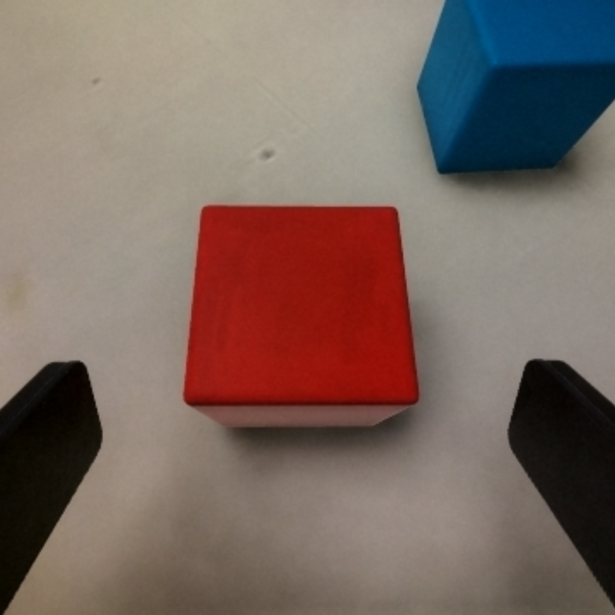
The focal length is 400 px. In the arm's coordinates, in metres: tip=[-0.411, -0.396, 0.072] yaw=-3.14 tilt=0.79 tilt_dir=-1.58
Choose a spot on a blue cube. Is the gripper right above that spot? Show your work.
Blue cube: pixel (486, 91)
Where the gripper would land: (299, 393)
Error right in the image ~ 0.059 m
Error up in the image ~ 0.088 m
Image right, in the arm's axes = (cos(yaw), sin(yaw)) = (cos(-3.14), sin(-3.14)) = (-1.000, -0.002)
Image up, in the arm's axes = (-sin(yaw), cos(yaw)) = (0.002, -1.000)
Move = error right * image right + error up * image up = 0.059 * (-1.000, -0.002) + 0.088 * (0.002, -1.000) = (-0.059, -0.088) m
Target = tip + move = (-0.411, -0.396) + (-0.059, -0.088) = (-0.470, -0.484) m
Length of the move = sqrt((-0.059)**2 + (-0.088)**2) = 0.106 m
Lined up (within 0.02 m)? 0.106 >= 0.02, so no
